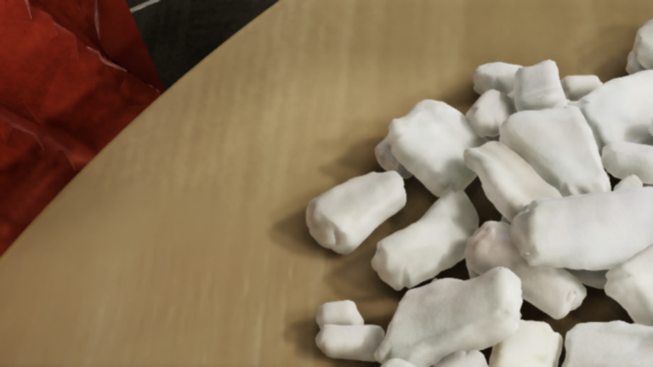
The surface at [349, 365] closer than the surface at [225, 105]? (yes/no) yes
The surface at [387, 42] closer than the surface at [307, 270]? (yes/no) no
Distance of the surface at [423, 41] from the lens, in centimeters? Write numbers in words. forty centimetres
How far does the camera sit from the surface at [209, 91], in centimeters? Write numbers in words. thirty-nine centimetres
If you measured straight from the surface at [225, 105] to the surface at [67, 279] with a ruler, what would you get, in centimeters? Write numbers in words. seven centimetres
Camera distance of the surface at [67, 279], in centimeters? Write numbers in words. thirty-five centimetres
